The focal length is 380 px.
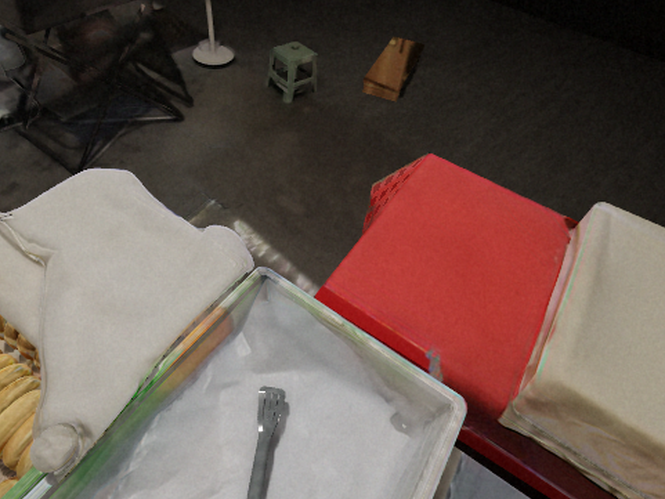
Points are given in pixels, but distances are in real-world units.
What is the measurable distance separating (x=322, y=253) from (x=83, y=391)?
1390 mm

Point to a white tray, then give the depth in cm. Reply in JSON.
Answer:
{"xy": [432, 477], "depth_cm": 52.5}

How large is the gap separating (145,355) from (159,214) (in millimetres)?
291

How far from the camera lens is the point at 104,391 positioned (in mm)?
491

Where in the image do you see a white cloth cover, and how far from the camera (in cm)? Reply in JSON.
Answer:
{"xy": [71, 249], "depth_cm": 61.3}

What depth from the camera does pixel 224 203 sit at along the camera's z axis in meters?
1.949

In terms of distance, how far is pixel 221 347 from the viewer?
0.633m

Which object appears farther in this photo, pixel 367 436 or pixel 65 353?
pixel 367 436

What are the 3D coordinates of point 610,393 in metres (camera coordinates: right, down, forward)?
(0.504, 0.265, 0.744)

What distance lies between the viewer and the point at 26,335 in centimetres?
53.5

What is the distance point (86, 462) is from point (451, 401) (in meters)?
0.515

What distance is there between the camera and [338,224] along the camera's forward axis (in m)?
1.967

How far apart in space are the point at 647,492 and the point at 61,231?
3.832 feet

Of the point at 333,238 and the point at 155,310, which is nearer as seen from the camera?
the point at 155,310

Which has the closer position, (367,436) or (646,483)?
(367,436)

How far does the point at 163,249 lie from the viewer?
0.667m

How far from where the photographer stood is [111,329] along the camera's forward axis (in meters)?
0.561

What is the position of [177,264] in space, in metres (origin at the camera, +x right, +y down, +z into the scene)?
(-0.278, 0.028, 0.652)

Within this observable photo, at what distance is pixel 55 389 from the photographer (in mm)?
489
